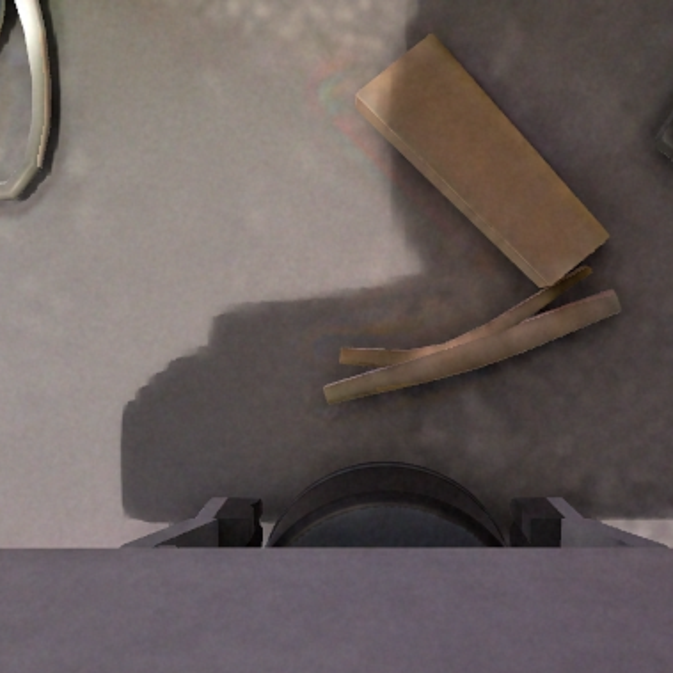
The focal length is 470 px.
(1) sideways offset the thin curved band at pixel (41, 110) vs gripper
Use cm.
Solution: Probably 10.5 cm to the left.
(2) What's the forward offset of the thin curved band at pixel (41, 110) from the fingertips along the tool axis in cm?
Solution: About 0.7 cm along the axis.
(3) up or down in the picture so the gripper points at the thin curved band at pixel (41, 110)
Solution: Shift up, then it points at the thin curved band at pixel (41, 110).
